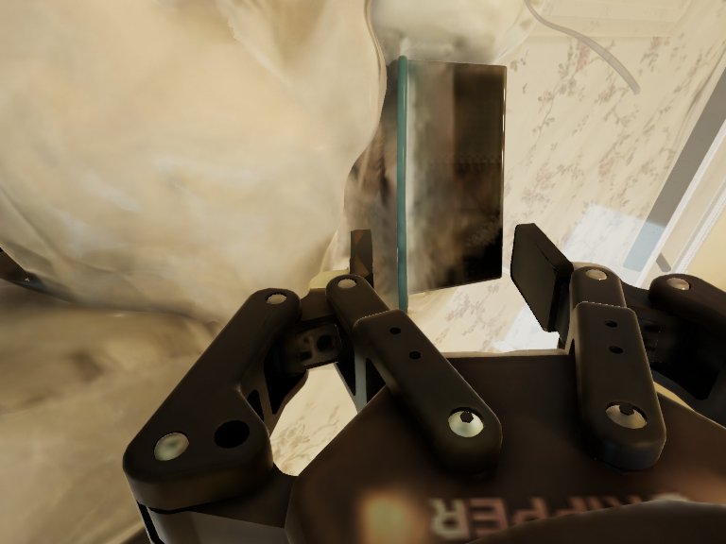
Question: Along the viewing direction, how far away is the dark rectangular slab seen at (470, 195)? No need to be exact. Answer in a sentence.
Answer: That's 0.17 m.

Question: How far away from the viewer does the spot at pixel (274, 155) sit? No need to be exact. Answer in a sentence.
Answer: The depth is 0.15 m.

Question: Depth estimate for the spot at pixel (459, 365), please. No need to be exact. Answer in a sentence.
Answer: The camera is 0.09 m from the spot at pixel (459, 365).

Question: Please compute the straight-line distance between the spot at pixel (13, 264) and the dark rectangular slab seen at (470, 195). No need to be exact. Answer in a sentence.
Answer: They're about 0.21 m apart.

